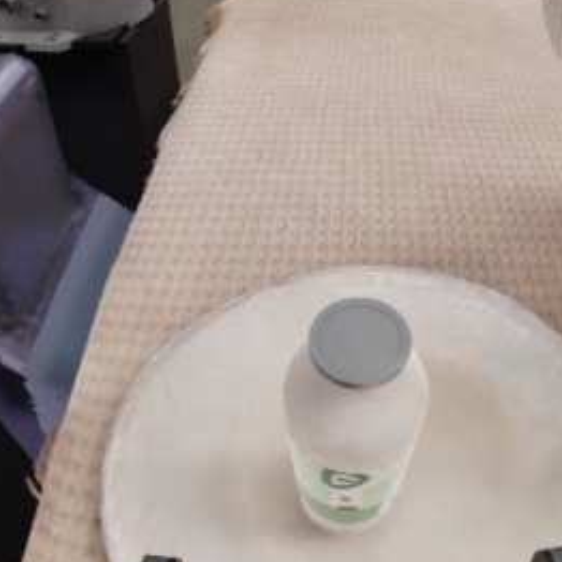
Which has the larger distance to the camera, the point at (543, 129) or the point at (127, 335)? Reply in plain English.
The farther one is the point at (543, 129).
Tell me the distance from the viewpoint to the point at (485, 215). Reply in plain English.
I'd estimate 32.7 cm.
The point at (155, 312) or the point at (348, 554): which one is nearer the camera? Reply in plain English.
The point at (348, 554) is closer to the camera.
